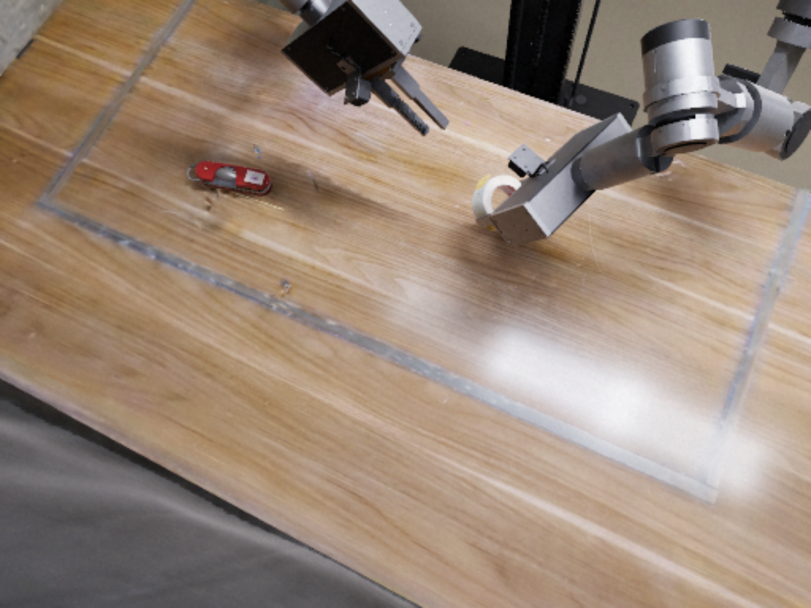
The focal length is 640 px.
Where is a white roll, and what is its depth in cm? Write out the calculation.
Position in the image: (480, 198)
Opposite edges: (473, 210), (511, 175)
Apparent size = sqrt((511 - 473)^2 + (210 - 175)^2) = 52 px
Real size ≈ 6.4 cm
Depth = focal length * real size / apparent size = 640 * 6.4 / 52 = 78.8 cm
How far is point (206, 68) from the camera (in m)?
1.07
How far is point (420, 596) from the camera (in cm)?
77.5
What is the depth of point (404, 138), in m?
1.00
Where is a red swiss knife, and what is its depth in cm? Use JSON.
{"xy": [232, 181], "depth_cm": 96.6}
